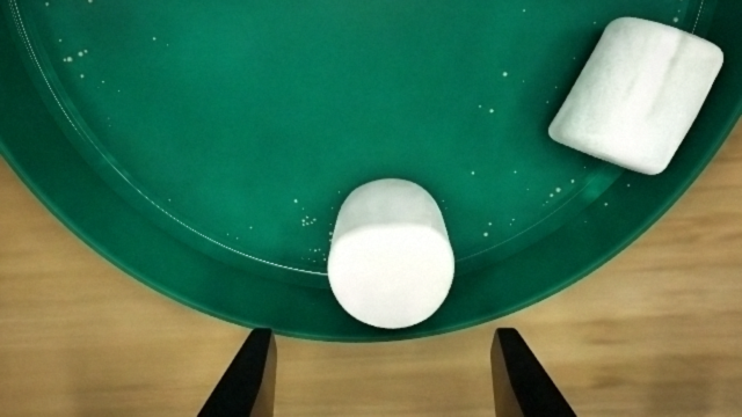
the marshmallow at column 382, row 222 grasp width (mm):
28
